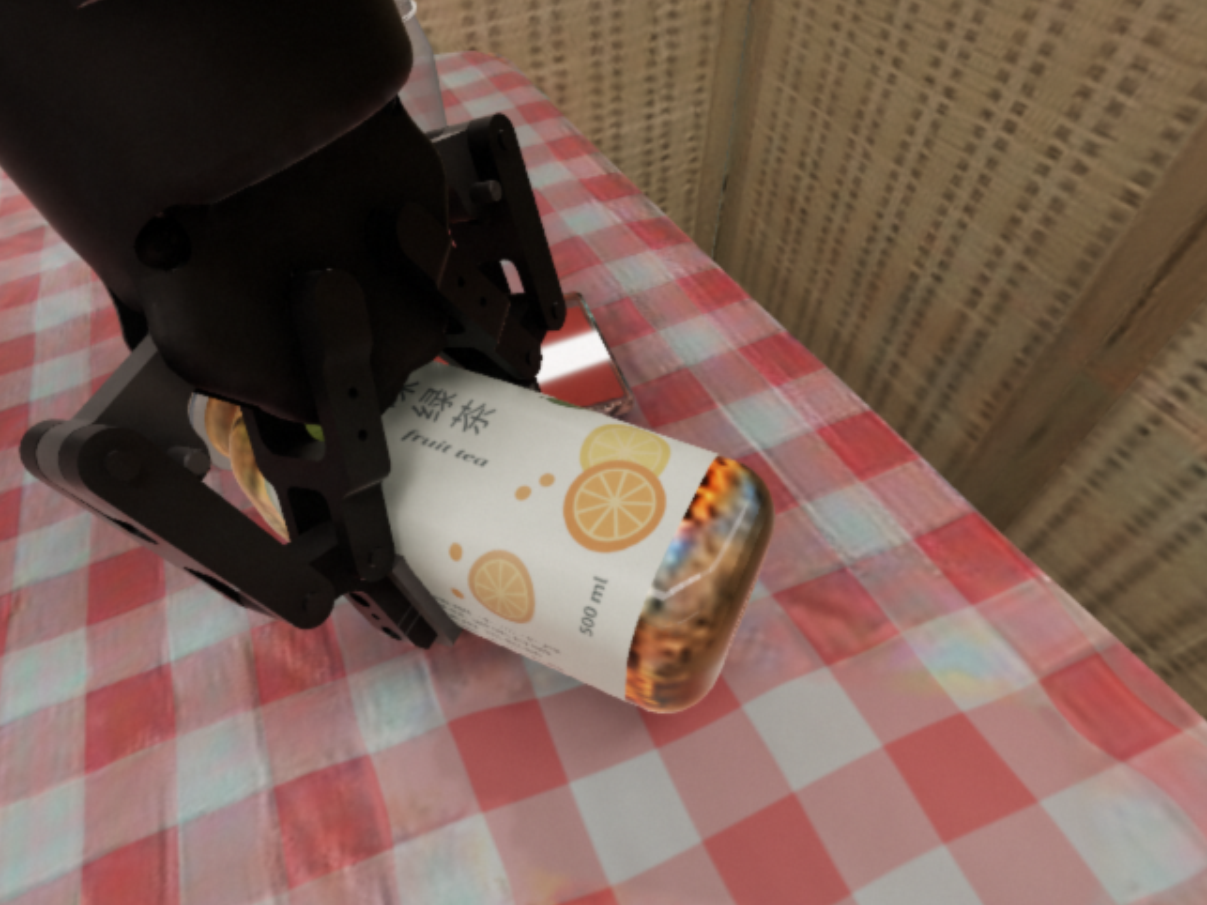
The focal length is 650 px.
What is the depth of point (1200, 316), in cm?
38.6
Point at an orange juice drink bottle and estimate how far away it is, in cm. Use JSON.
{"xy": [535, 537], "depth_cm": 14.8}
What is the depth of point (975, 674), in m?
0.220
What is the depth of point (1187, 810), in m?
0.192
